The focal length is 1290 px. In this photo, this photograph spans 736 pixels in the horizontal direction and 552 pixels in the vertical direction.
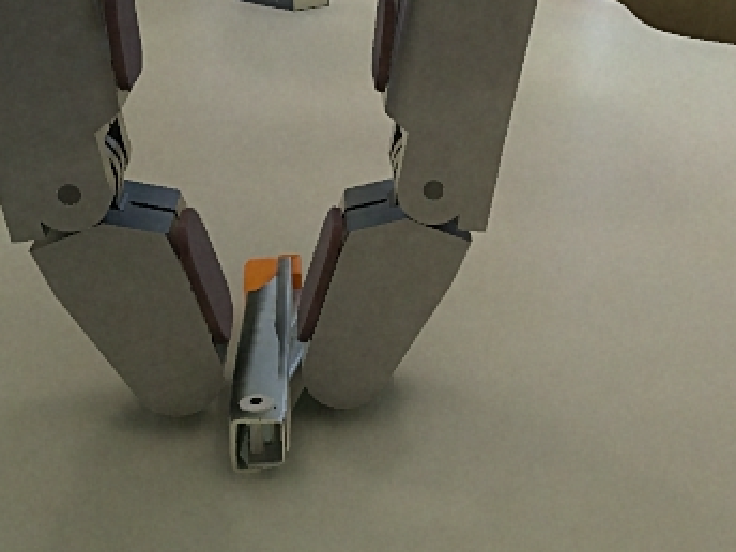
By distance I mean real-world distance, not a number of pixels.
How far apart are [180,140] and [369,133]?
78 mm

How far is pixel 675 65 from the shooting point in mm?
713

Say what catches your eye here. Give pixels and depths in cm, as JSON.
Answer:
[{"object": "silver stapler", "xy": [266, 349], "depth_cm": 33.6}]

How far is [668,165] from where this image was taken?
0.53 meters

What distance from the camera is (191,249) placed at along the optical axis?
31.8 cm

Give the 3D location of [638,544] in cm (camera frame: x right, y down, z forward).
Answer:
(5.8, 5.8, 27.6)

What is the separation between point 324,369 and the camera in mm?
326

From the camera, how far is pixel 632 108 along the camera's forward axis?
622 mm

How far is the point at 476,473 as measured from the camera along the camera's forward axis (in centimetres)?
30.6

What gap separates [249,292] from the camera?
372 millimetres

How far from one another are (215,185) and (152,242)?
0.20 metres

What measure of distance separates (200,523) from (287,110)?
1.136 ft

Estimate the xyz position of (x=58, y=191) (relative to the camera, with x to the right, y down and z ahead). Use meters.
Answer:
(-0.066, -0.019, 0.305)

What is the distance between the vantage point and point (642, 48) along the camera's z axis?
2.482 ft

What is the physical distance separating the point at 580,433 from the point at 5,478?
0.430ft
